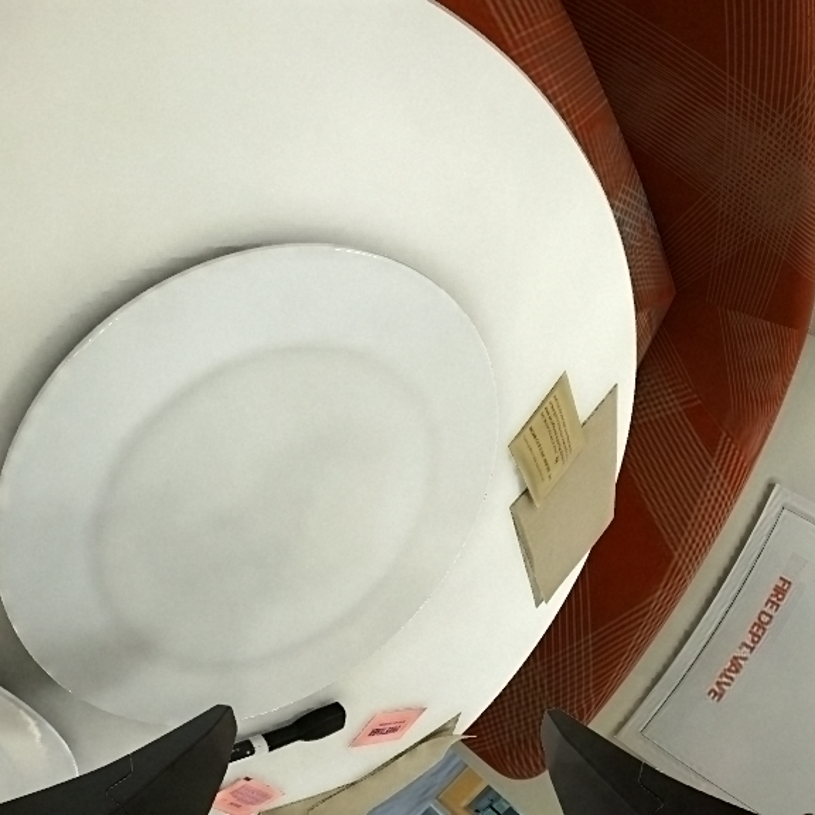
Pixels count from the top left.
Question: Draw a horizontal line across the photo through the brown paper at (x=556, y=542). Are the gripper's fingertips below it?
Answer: yes

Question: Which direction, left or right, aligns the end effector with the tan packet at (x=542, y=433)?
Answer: right

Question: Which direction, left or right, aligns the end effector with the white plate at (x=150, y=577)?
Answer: left

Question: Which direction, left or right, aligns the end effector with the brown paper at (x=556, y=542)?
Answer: right

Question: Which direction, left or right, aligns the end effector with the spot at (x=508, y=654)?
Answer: right

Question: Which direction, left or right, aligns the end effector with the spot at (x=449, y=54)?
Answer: right

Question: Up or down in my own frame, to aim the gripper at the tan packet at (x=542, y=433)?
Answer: up

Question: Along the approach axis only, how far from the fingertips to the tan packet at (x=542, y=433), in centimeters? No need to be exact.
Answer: approx. 14 centimeters

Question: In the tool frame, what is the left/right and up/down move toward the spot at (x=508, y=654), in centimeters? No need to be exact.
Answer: 10 centimeters to the right, 18 centimeters down

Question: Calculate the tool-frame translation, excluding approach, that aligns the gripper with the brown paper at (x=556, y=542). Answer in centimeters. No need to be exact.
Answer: 11 centimeters to the right, 5 centimeters down

